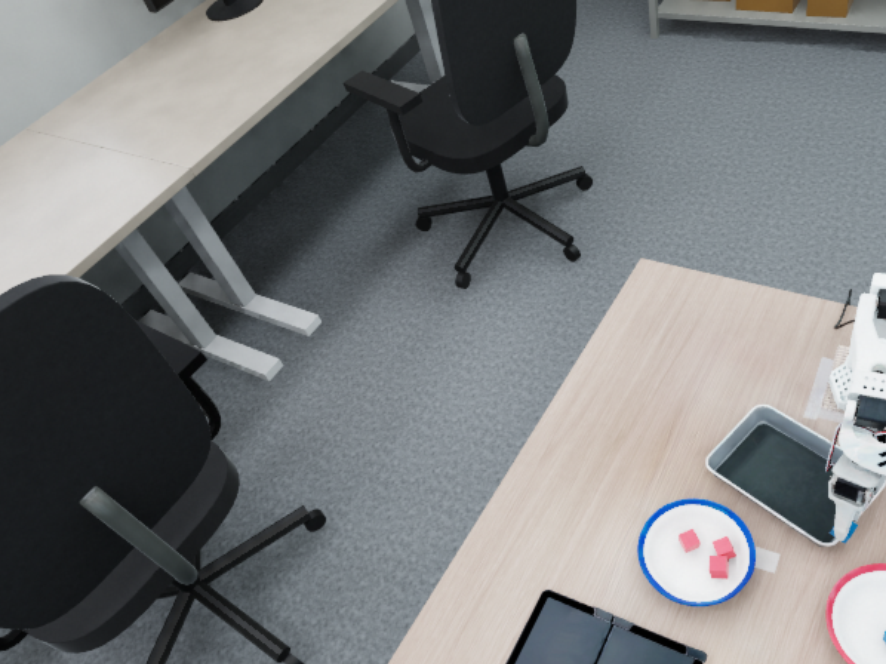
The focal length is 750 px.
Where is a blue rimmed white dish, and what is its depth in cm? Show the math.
Position in the image: (665, 568)
Endpoints: (637, 552), (755, 552)
Size in the image = 755 - 637 = 118 px
Actual size ~ 14.3 cm
Distance = focal length * actual size / size in the image = 750 * 14.3 / 118 = 90.9 cm
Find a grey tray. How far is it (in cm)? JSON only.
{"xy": [714, 460], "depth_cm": 103.5}
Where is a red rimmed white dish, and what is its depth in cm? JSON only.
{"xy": [857, 626], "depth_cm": 86.9}
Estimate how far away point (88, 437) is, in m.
1.187
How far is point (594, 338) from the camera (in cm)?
123.9
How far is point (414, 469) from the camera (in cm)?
205.5
